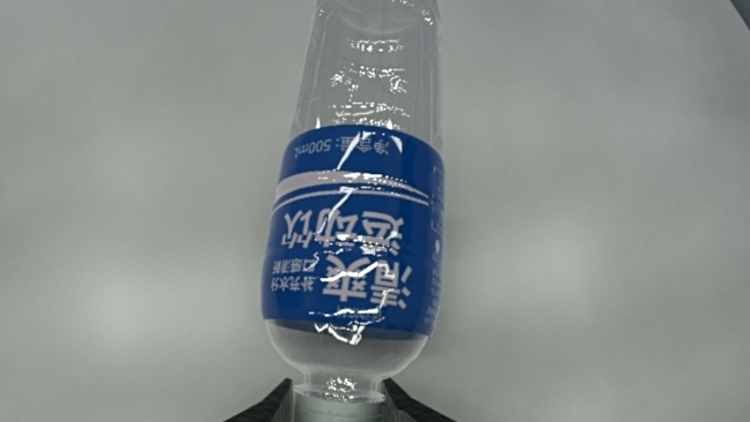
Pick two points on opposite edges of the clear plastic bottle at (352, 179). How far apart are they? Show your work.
True size ≈ 6.0 cm
Edge pixels: (280, 170), (445, 191)
Size in the image = √((445 − 280)² + (191 − 170)²) = 166 px
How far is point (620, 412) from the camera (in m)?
0.171
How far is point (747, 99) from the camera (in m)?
0.240
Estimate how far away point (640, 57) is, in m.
0.250
